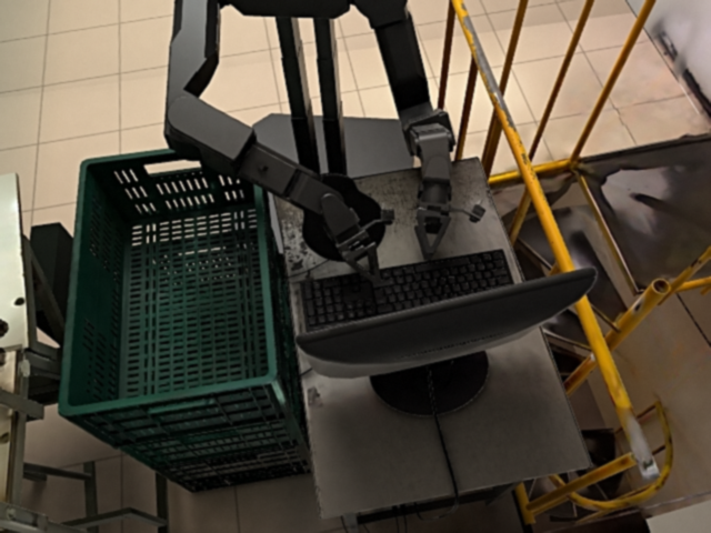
Q1. From this vantage point, how far off is the black monitor at (479,329)? Answer in meters.
A1. 0.88 meters

Q2. Figure out whether the yellow metal railing at (491,83) or point (102,446) is nearer the camera.
A2. the yellow metal railing at (491,83)

Q3. What's the depth to the green plastic crate at (106,419)? Answer in meters.
A3. 1.14 meters

Q4. Tell me the distance between the camera and point (532,198). Answer in meters.
A4. 1.23 meters

Q5. Which is closest to the camera between point (77,137) and point (297,505)?
A5. point (297,505)

